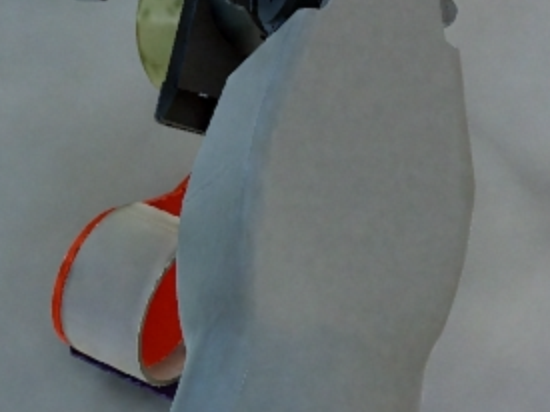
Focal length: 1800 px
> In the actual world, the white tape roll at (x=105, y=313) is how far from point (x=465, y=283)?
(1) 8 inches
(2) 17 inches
1
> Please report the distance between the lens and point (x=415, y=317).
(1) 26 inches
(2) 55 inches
1
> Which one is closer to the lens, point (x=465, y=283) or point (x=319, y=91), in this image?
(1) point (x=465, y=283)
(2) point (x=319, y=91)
2
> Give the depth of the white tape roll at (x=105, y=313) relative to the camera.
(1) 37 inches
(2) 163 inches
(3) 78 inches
1
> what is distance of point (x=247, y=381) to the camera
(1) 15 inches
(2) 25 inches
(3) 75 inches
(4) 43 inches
2
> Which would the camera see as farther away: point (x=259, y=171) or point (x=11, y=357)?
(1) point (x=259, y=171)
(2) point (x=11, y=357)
2
